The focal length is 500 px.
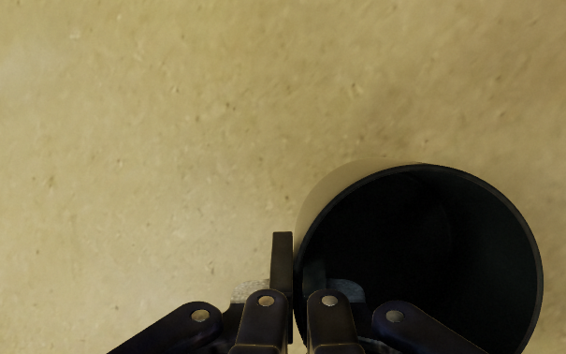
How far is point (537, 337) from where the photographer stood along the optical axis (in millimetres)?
300

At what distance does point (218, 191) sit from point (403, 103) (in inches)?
4.79

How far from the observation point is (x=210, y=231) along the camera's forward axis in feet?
0.99

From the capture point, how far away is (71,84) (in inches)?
11.71

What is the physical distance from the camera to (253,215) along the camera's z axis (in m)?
0.30

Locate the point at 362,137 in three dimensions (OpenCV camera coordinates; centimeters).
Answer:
(4.7, -2.3, 29.4)

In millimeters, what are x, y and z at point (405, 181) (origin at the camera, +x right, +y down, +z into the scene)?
(57, 2, 229)

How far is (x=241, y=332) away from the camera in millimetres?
127

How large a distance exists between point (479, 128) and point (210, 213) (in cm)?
16.8

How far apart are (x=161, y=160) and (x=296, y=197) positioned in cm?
8.3

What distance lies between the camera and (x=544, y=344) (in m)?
0.30

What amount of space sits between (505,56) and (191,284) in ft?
0.76

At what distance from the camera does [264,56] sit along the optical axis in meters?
0.29

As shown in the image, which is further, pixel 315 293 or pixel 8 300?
pixel 8 300

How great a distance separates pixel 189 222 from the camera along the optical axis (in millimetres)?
301

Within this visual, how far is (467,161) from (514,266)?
0.13 meters

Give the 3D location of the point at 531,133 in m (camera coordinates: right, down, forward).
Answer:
(0.148, -0.026, 0.290)

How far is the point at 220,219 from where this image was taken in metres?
0.30

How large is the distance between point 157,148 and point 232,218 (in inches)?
2.40
